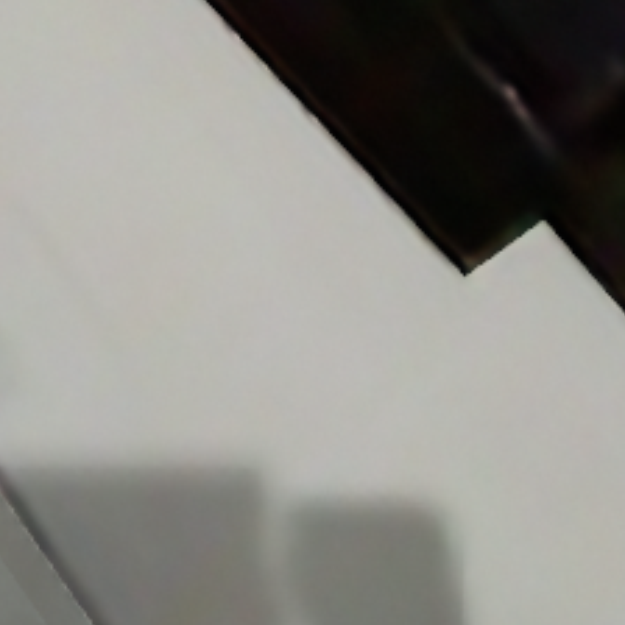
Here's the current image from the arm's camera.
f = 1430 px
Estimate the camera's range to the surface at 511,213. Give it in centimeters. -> It's roughly 22.4 centimeters from the lens.
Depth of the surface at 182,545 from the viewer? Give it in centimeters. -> Maybe 18.9 centimeters.
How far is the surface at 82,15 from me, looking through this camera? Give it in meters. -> The camera is 0.225 meters from the surface at 82,15.
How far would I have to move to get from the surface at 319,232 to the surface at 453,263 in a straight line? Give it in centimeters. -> About 2.1 centimeters apart.
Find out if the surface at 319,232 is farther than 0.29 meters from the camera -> no
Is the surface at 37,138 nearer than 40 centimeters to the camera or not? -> yes
